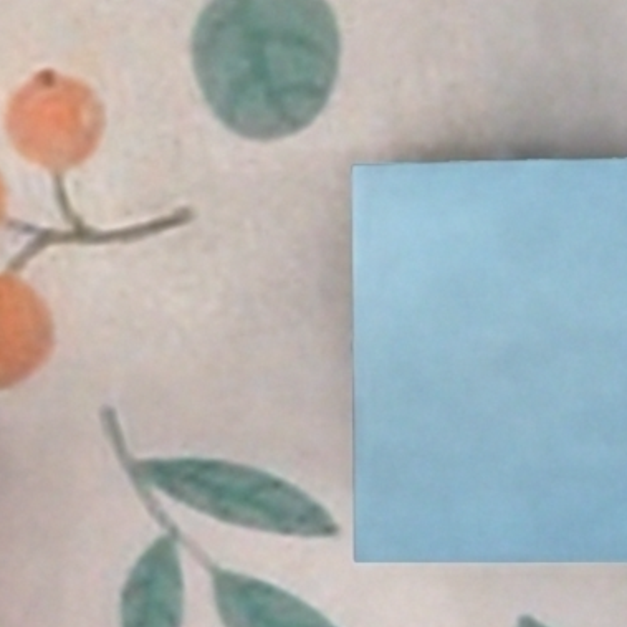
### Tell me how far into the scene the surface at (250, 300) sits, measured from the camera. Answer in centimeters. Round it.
26

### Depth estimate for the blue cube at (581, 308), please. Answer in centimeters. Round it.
19

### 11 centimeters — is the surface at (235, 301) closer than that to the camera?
no

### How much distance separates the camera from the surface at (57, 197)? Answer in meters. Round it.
0.27

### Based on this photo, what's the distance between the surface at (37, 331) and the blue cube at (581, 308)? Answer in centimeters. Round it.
14

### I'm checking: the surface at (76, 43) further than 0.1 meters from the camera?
yes

